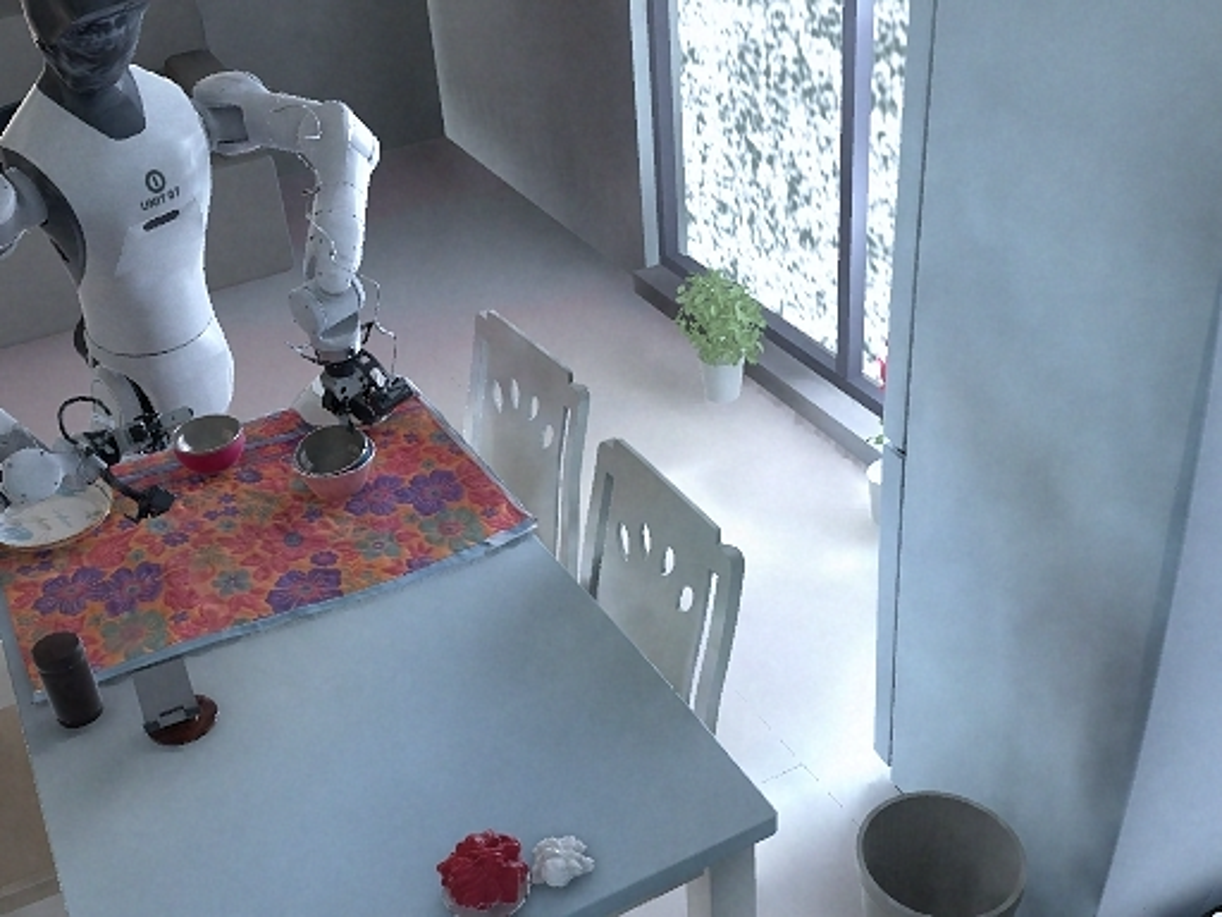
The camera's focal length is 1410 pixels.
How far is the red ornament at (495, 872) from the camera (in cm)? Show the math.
True span ~ 10.2 cm
Opposite edges: (439, 872), (527, 872)
Apparent span = 527 - 439 = 88 px
Distance = focal length * true span / apparent span = 1410 * 10.2 / 88 = 163.4 cm
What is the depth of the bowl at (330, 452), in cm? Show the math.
True span ~ 12.0 cm
Opposite edges: (296, 462), (364, 439)
Apparent span = sqrt((364 - 296)**2 + (462 - 439)**2) = 72 px
Distance = focal length * true span / apparent span = 1410 * 12.0 / 72 = 235.0 cm
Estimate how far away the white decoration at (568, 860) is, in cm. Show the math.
True span ~ 6.8 cm
Opposite edges: (534, 860), (591, 860)
Apparent span = 591 - 534 = 57 px
Distance = focal length * true span / apparent span = 1410 * 6.8 / 57 = 168.2 cm
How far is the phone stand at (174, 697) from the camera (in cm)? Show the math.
True span ~ 11.1 cm
Opposite edges: (164, 664), (188, 742)
Apparent span = sqrt((188 - 164)**2 + (742 - 664)**2) = 82 px
Distance = focal length * true span / apparent span = 1410 * 11.1 / 82 = 190.9 cm
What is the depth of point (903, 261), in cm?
216.6
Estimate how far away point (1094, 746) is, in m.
2.105
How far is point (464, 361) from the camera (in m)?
4.278
